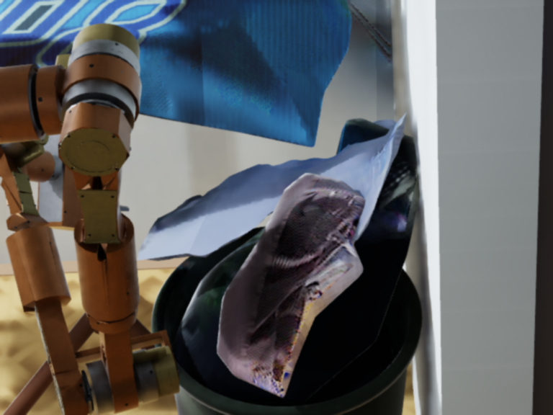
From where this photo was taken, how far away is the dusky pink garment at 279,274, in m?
It's about 2.56 metres away.
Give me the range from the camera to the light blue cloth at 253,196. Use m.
I'd estimate 2.73 metres.
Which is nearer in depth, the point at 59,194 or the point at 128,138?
Should be the point at 128,138.
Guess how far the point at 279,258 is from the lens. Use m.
About 2.57 metres from the camera.
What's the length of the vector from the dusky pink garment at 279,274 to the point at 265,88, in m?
roughly 0.31 metres
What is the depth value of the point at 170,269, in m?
Roughly 3.64 metres.
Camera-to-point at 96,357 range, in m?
Somewhere near 2.26 metres.
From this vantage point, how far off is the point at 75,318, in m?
Roughly 3.55 metres.
